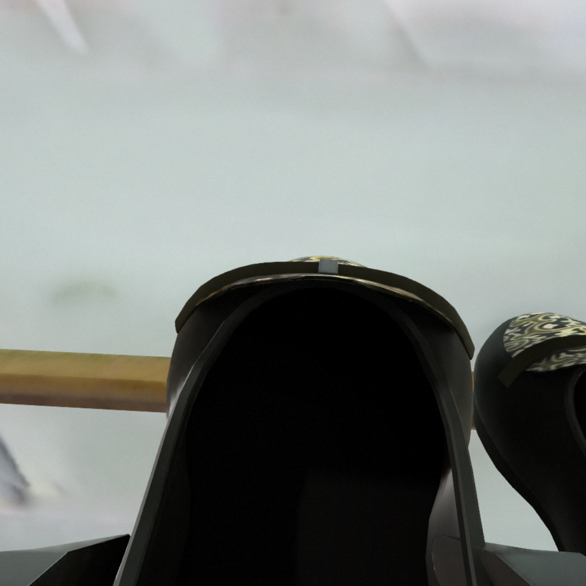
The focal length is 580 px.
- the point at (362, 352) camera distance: 0.21 m
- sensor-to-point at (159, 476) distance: 0.10 m
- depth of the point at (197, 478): 0.15 m
